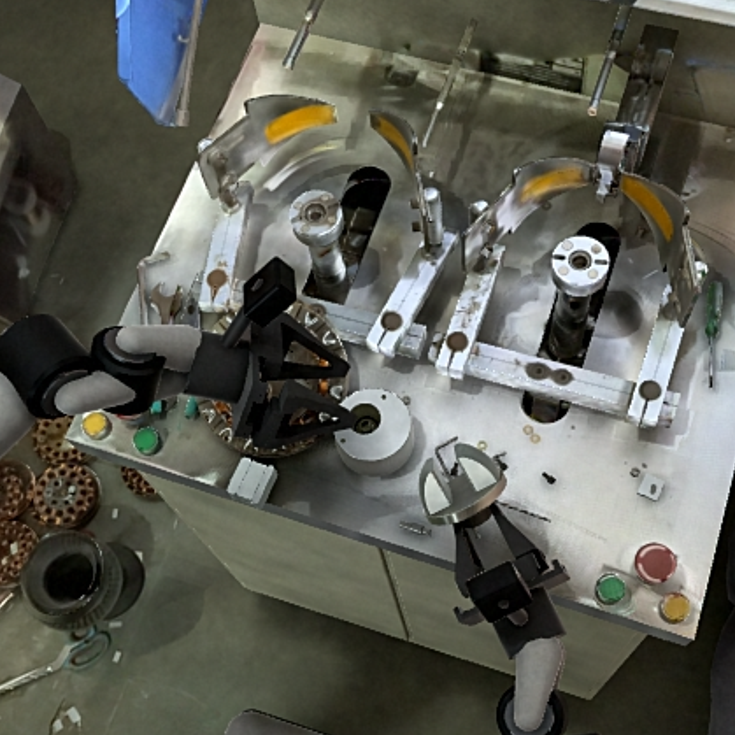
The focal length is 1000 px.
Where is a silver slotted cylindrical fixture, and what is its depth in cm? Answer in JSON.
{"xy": [439, 511], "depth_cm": 89.1}
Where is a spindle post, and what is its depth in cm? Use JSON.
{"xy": [576, 258], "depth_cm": 98.0}
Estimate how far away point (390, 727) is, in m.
1.761
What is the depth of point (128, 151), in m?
2.193
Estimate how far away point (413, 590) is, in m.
1.306
